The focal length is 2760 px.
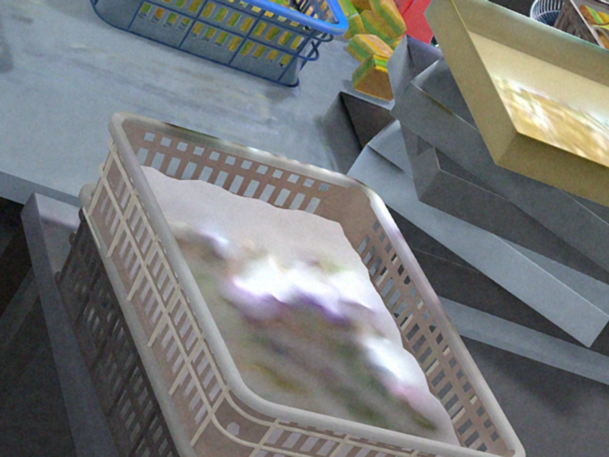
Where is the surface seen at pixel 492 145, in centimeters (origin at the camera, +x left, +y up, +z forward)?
(-27.7, 12.3, 407.3)

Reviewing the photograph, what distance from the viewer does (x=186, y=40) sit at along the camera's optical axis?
173.80 inches

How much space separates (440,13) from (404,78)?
122 mm

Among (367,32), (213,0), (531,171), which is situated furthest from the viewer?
(367,32)

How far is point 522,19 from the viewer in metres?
4.428

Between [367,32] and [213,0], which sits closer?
[213,0]

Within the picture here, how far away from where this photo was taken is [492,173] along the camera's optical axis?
13.557 ft

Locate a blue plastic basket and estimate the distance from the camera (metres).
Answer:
(127,11), 4.358 metres

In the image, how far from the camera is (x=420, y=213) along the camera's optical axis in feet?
13.770

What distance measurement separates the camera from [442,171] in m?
4.100

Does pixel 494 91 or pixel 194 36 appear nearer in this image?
pixel 494 91

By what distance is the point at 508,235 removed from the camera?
13.689 feet

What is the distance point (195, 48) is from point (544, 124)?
0.583 m

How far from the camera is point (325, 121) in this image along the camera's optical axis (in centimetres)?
447.5

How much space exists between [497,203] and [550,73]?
39.4cm

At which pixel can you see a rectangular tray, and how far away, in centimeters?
[562,137], 426.6 centimeters

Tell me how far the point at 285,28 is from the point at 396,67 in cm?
19.0

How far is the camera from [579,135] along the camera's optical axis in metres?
4.308

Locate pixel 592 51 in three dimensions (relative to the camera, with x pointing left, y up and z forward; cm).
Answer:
(-47.0, 28.9, 449.4)
